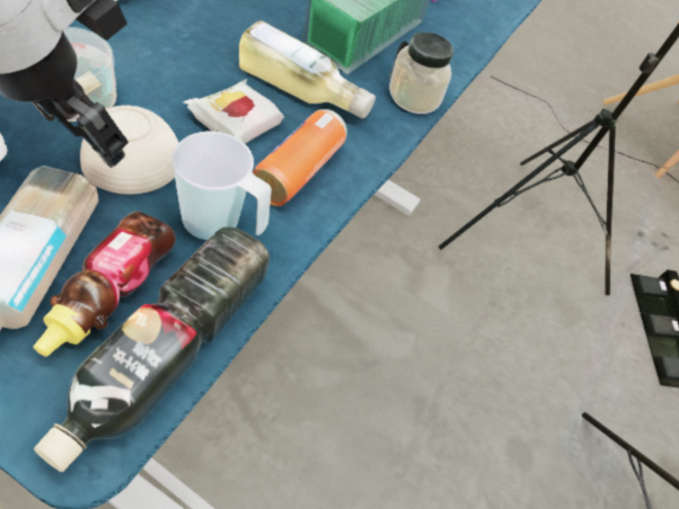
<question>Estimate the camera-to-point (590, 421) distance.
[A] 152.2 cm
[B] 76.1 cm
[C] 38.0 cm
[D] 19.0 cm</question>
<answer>A</answer>
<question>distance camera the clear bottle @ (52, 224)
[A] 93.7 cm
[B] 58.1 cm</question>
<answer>B</answer>
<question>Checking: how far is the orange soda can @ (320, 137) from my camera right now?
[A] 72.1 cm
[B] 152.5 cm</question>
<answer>A</answer>
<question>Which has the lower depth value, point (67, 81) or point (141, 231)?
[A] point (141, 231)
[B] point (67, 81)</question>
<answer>B</answer>
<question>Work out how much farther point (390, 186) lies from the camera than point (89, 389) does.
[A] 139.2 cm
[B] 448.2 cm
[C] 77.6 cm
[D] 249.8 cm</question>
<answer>A</answer>
